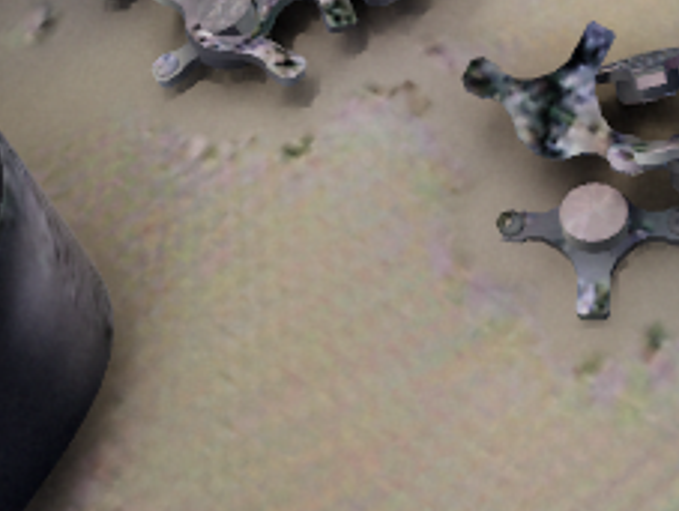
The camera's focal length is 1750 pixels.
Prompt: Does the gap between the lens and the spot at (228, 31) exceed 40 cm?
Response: No.

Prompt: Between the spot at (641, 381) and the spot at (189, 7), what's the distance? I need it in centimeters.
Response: 9.9 cm.

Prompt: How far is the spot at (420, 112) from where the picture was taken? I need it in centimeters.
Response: 29.1 cm.

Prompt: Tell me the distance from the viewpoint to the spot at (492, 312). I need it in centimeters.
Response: 27.8 cm.

